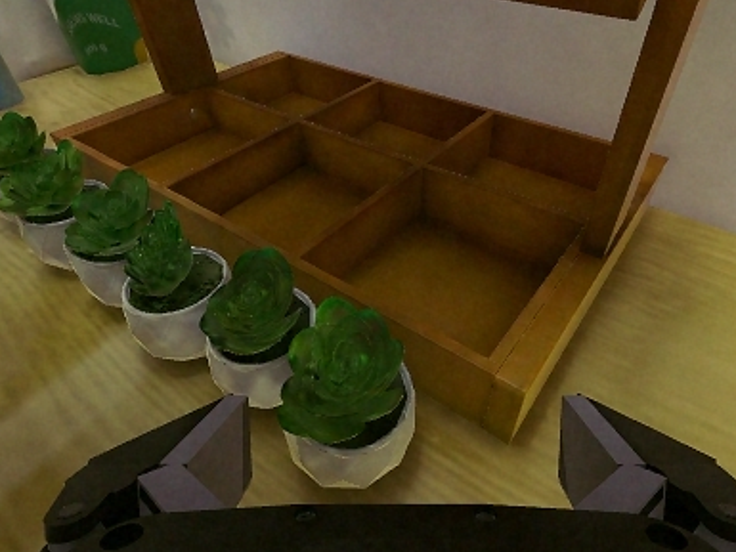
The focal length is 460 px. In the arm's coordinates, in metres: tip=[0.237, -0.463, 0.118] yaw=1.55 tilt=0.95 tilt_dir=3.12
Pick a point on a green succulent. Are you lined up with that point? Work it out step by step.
Green succulent: pixel (345, 405)
Where the gripper would land if it went straight down: (407, 515)
Error right in the picture ≈ -0.027 m
Error up in the picture ≈ 0.025 m
Picture right, in the arm's axes = (cos(yaw), sin(yaw)) = (cos(1.55), sin(1.55)) = (0.021, 1.000)
Picture up, in the arm's axes = (-sin(yaw), cos(yaw)) = (-1.000, 0.021)
Move = error right × picture right + error up × picture up = -0.027 × (0.021, 1.000) + 0.025 × (-1.000, 0.021) = (-0.026, -0.026) m
Target = tip + move = (0.237, -0.463) + (-0.026, -0.026) = (0.211, -0.489) m
Distance to move = √((-0.026)² + (-0.026)²) = 0.037 m
Lined up (within 0.02 m)? 0.037 ≥ 0.02, so no
